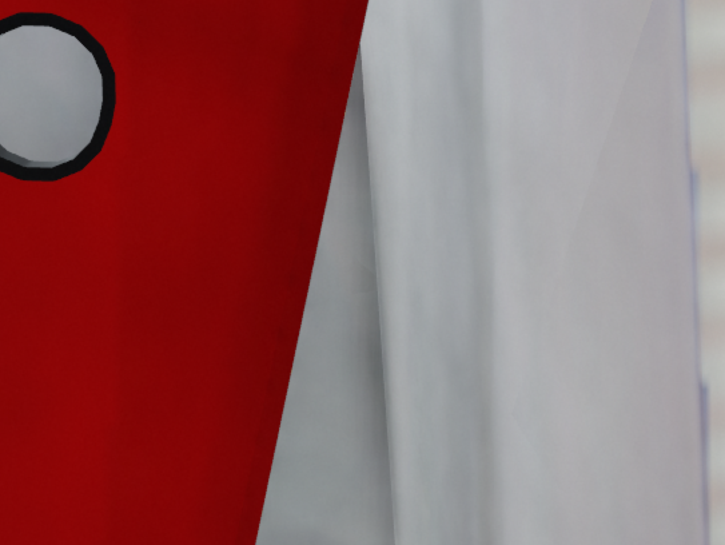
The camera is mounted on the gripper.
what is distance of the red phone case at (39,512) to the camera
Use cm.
~25.2 cm
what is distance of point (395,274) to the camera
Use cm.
~34.4 cm
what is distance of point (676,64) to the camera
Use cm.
~16.6 cm
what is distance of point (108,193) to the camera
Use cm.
~24.1 cm
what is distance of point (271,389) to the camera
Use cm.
~25.0 cm
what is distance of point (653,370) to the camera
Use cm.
~18.5 cm
